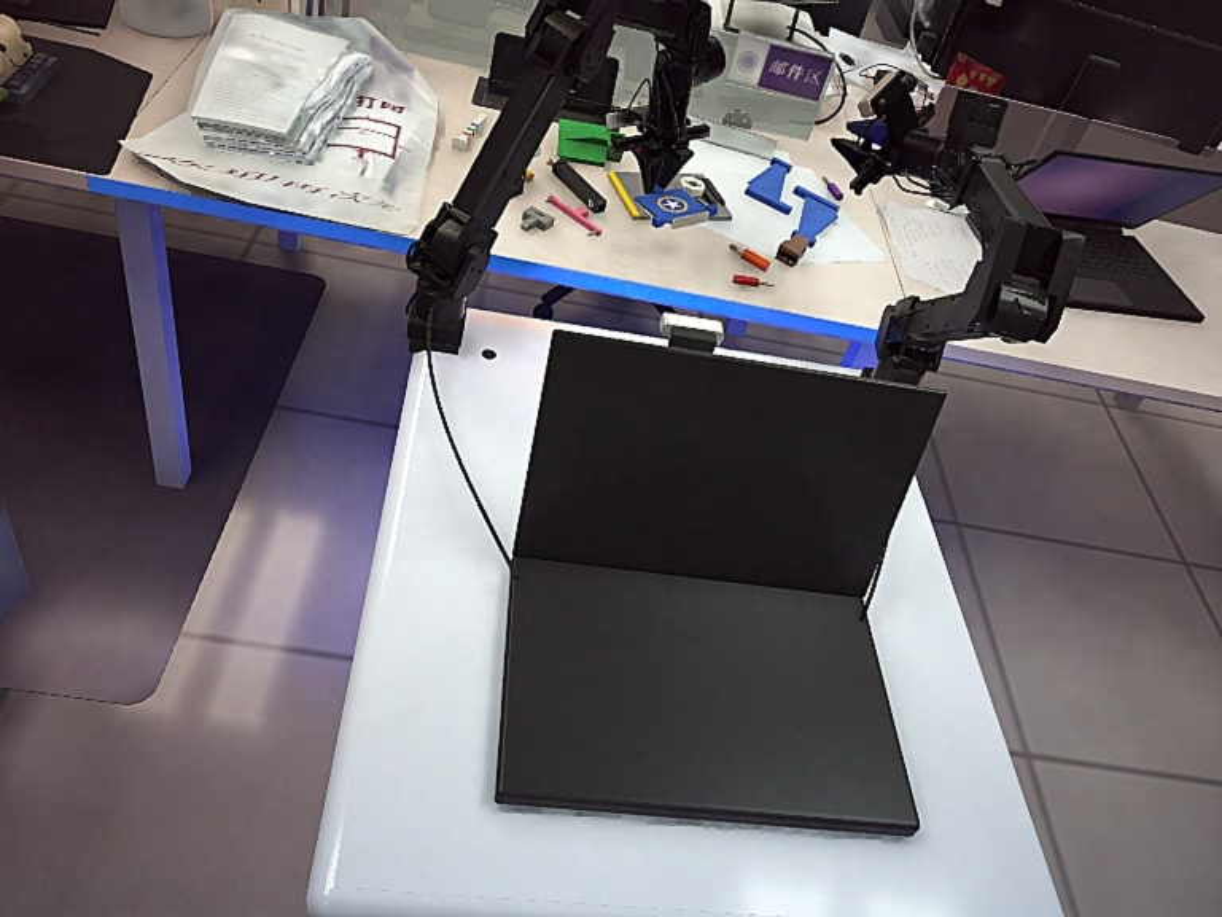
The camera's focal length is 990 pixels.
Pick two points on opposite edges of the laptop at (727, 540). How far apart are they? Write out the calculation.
Physical size ≈ 41.0 cm
Edges: (705, 821), (742, 358)
Size in the image = √((742 − 705)² + (821 − 358)²) = 464 px
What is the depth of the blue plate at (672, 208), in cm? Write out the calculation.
Physical size ≈ 11.4 cm
Edges: (639, 204), (715, 214)
Size in the image = √((715 − 639)² + (214 − 204)²) = 77 px
Distance = focal length × physical size ÷ size in the image = 990 × 11.4 ÷ 77 = 146.6 cm
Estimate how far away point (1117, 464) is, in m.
2.659
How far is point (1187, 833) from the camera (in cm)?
186.1
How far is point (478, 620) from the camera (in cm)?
96.6
